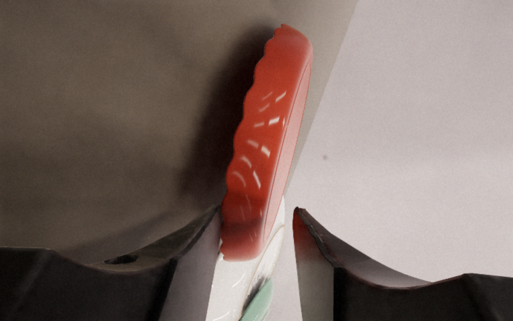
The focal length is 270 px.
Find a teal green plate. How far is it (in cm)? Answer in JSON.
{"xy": [260, 300], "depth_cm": 30.4}
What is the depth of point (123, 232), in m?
0.12
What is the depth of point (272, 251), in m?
0.35
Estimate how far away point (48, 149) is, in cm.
8.3
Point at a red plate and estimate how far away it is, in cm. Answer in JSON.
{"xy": [254, 180], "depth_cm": 13.1}
